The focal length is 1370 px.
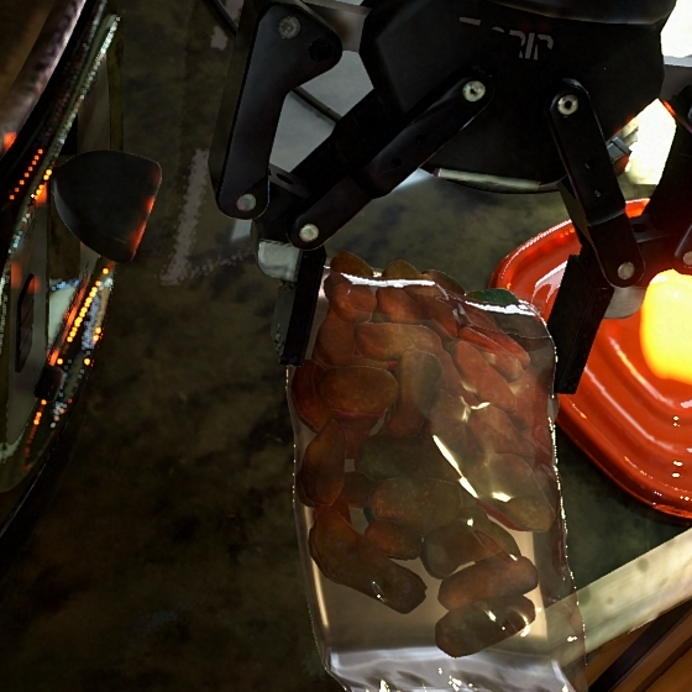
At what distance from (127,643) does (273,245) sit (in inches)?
7.51

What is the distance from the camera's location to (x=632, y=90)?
14.32 inches

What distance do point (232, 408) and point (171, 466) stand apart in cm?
3.9

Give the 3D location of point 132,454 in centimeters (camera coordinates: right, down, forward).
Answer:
(-8.4, 4.2, 53.9)

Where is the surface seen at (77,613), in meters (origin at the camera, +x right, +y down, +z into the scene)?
(-0.097, 0.097, 0.496)

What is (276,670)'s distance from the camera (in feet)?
1.65

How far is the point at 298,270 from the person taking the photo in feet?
1.23

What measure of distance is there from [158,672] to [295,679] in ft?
0.16

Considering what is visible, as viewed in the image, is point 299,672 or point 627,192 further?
point 627,192

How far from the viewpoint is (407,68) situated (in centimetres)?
35.0

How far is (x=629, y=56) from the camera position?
35.8 centimetres

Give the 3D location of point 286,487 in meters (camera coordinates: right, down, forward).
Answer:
(-0.024, 0.056, 0.547)

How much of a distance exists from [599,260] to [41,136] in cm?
16.0

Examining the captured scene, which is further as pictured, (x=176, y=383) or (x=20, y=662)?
(x=176, y=383)

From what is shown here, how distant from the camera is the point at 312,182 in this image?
38.3 cm

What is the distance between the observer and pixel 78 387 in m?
0.52

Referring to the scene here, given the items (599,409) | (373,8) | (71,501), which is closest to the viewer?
(373,8)

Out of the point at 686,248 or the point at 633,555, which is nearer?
the point at 686,248

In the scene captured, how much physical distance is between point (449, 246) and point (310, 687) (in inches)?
9.05

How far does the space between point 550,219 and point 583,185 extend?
30.4 cm

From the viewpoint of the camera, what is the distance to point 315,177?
15.07 inches

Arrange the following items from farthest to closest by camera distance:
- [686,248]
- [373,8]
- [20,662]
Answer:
[20,662], [686,248], [373,8]

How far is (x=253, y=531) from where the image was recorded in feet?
1.75
